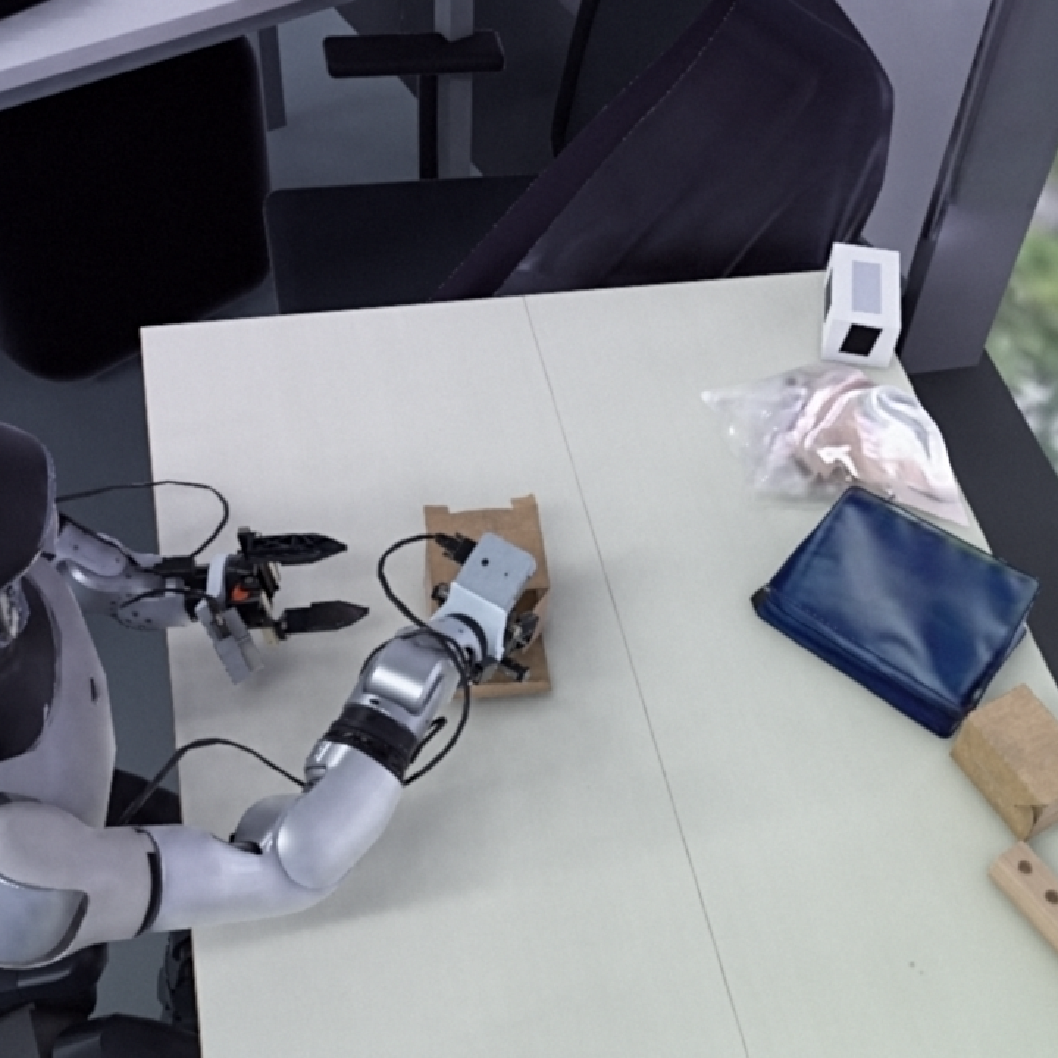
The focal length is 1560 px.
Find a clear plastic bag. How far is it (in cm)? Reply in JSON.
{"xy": [855, 422], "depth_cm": 155.3}
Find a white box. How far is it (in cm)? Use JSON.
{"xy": [851, 309], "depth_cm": 165.4}
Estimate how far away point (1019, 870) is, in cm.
128.8
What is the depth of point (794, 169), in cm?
176.0
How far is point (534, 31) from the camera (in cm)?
261.3
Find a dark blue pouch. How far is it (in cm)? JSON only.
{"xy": [869, 570], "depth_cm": 144.0}
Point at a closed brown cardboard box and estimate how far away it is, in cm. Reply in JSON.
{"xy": [1026, 753], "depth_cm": 131.6}
